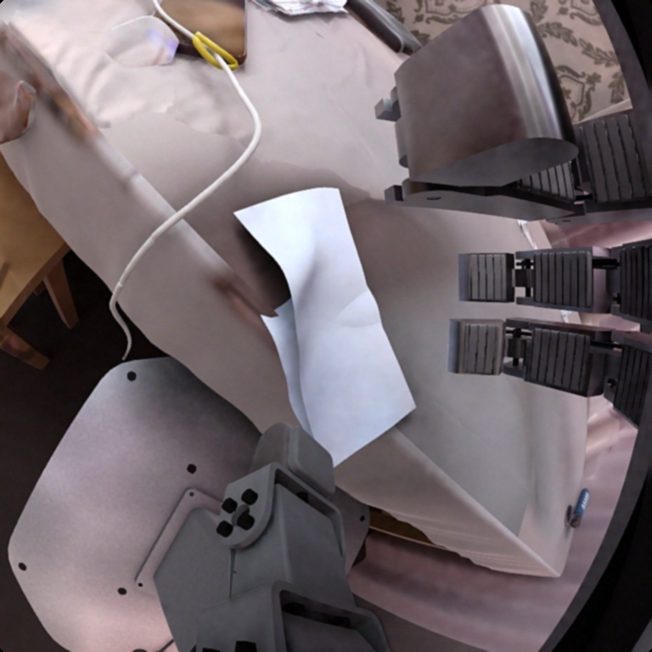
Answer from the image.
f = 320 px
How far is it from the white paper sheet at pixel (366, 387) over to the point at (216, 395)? ~30.7 cm
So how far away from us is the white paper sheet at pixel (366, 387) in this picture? ~16.6 cm
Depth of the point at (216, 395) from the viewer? ~41.2 cm
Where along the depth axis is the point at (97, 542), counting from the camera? ~25.8 cm
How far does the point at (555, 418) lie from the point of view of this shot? ~39.9 cm
